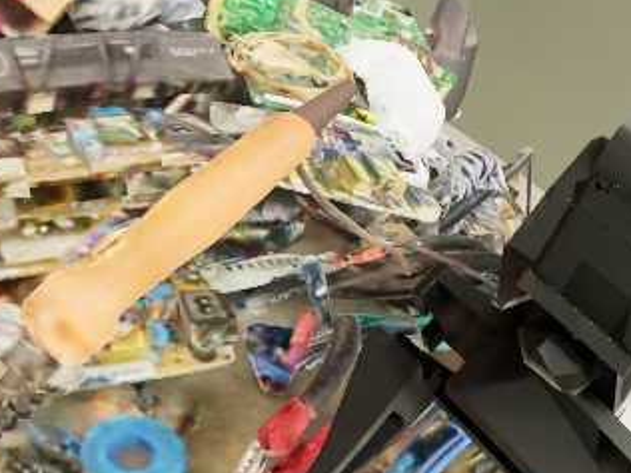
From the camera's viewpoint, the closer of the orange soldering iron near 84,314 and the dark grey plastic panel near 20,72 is the orange soldering iron.
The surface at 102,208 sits 240 mm from the camera.
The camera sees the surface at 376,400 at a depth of 141 mm.
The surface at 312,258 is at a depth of 348 mm.
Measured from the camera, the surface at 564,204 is 153 mm away.
